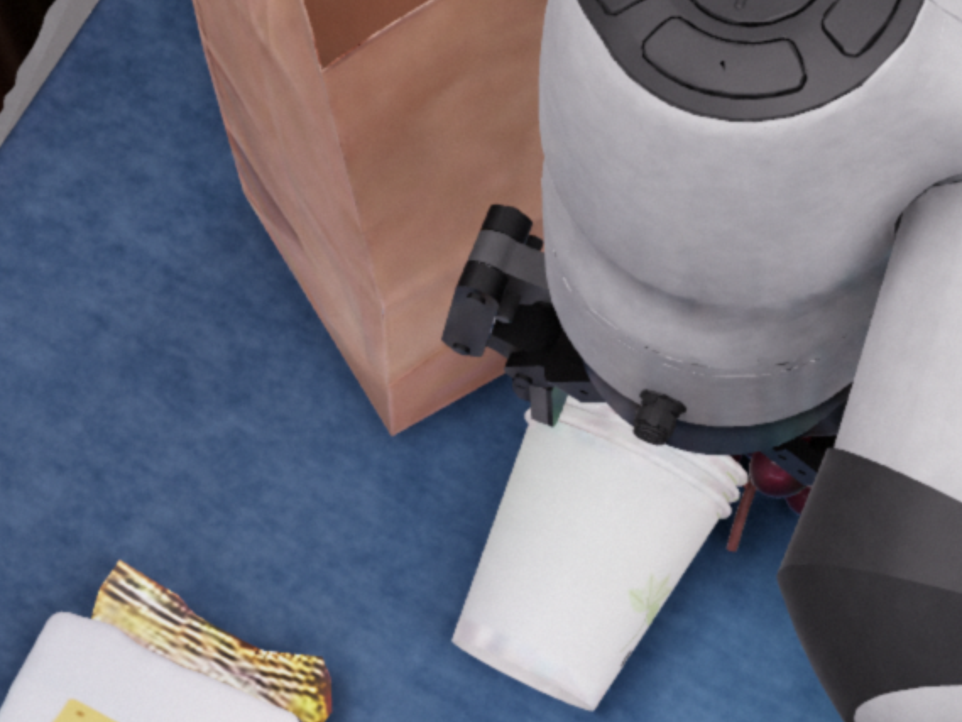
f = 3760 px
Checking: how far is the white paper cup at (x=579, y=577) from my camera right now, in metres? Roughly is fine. roughly 1.2 m
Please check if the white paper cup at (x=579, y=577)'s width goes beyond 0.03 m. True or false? true
